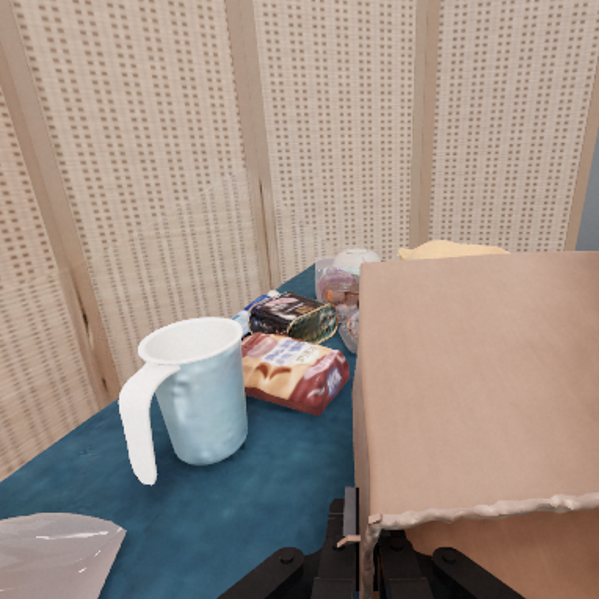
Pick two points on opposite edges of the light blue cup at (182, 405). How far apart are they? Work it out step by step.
True size ≈ 11.9 cm
Endpoints: (178, 321), (185, 462)
Size in the image = √((185 - 178)² + (462 - 321)²) = 141 px
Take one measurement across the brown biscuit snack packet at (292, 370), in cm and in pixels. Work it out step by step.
True size ≈ 7.6 cm
Endpoints: (282, 406), (301, 340)
Size in the image = √((301 - 282)² + (406 - 340)²) = 69 px
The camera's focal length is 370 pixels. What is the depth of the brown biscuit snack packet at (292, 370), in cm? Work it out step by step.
Depth = focal length · true size / size in the image = 370 · 7.6 / 69 = 40.8 cm
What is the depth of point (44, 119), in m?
0.814
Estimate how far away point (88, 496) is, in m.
0.286
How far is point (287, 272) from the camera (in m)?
1.179
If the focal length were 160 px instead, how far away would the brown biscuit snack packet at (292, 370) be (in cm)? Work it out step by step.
Depth = focal length · true size / size in the image = 160 · 7.6 / 69 = 17.6 cm
